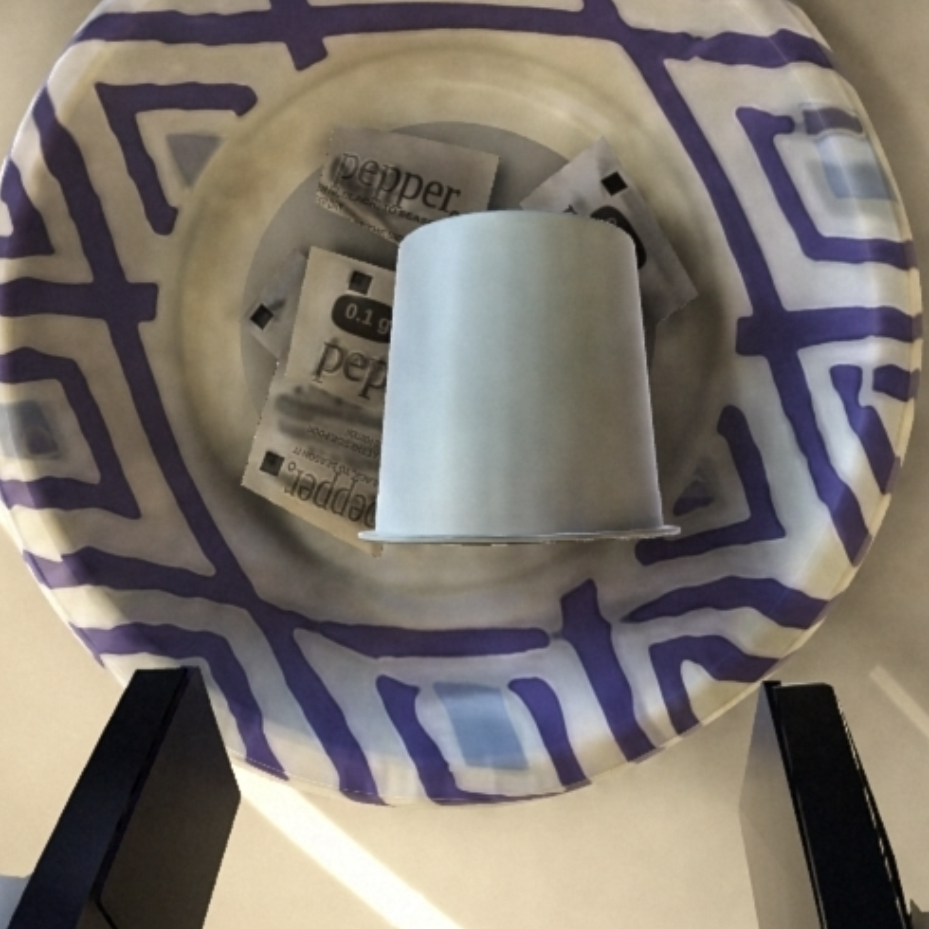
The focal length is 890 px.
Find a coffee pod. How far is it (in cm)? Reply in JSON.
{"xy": [522, 385], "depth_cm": 11.7}
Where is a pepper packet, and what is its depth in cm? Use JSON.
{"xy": [385, 184], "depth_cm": 15.3}
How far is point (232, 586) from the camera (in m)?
0.142
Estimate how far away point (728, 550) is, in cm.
14.1
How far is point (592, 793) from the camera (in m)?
0.169
